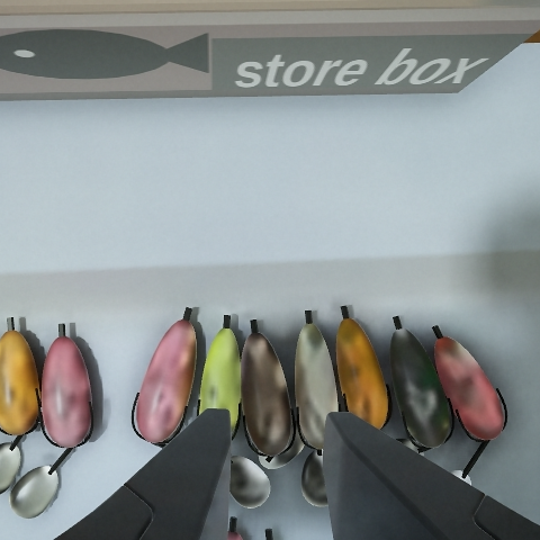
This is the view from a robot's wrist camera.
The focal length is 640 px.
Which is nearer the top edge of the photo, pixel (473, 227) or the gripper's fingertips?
pixel (473, 227)
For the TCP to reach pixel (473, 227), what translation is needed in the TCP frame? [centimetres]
7.6 centimeters to the right / 1.5 centimeters up / 11.3 centimeters forward
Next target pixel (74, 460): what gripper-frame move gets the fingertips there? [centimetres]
5.6 centimeters to the left / 5.6 centimeters down / 8.6 centimeters forward
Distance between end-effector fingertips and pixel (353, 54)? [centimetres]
about 11.4 centimeters
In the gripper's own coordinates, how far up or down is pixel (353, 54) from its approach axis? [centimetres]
6.8 centimeters up
